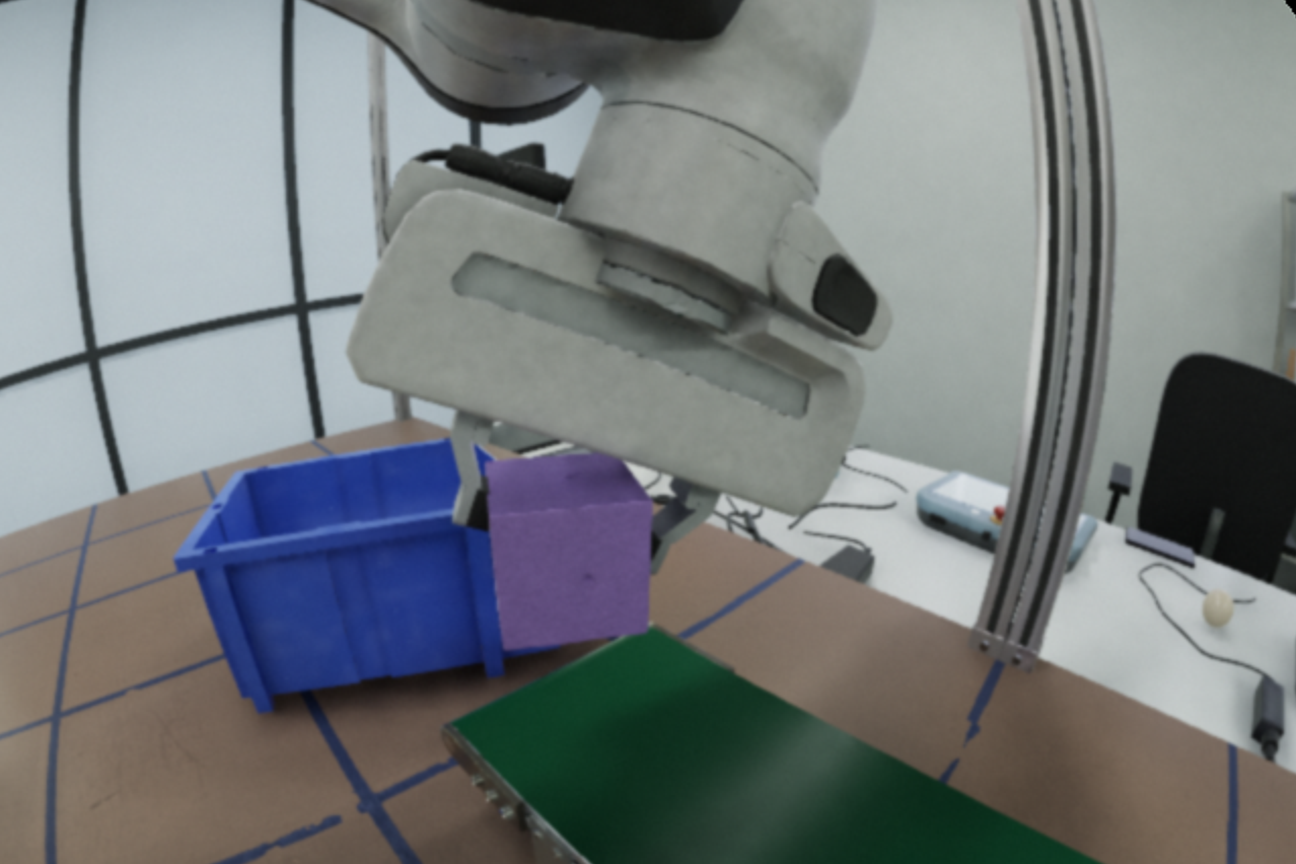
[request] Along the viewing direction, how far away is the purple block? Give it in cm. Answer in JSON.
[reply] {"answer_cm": 22.3}
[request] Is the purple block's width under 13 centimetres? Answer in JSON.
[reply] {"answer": true}
